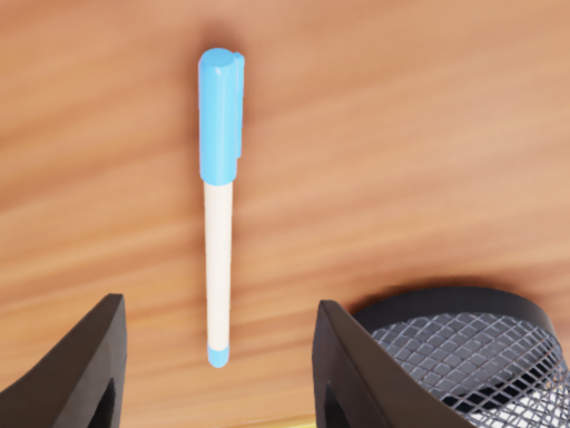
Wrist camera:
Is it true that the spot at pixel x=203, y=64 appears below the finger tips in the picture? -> No
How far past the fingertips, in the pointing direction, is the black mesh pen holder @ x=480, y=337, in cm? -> 8.4cm
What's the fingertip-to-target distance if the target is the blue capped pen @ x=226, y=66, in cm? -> 5.8cm
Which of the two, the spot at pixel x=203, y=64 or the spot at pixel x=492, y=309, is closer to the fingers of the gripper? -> The spot at pixel x=203, y=64
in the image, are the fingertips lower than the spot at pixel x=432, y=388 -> No
